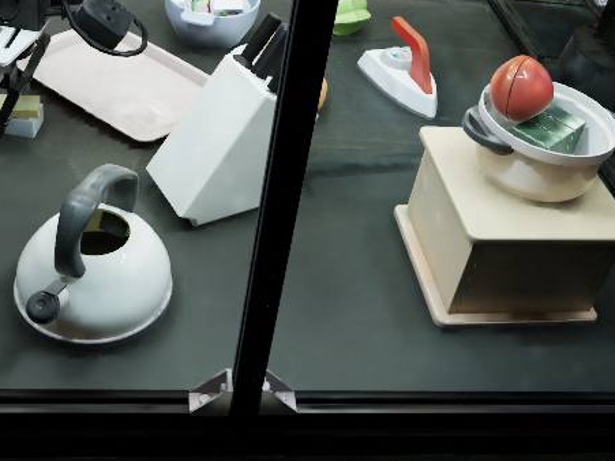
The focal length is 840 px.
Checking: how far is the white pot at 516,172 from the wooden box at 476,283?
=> Around 9.8 centimetres, point to point.
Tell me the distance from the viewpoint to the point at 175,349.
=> Roughly 66.8 centimetres from the viewpoint.
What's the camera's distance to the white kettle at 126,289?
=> It's roughly 63.6 centimetres from the lens.
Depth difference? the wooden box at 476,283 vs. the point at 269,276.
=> 17.8 centimetres behind.
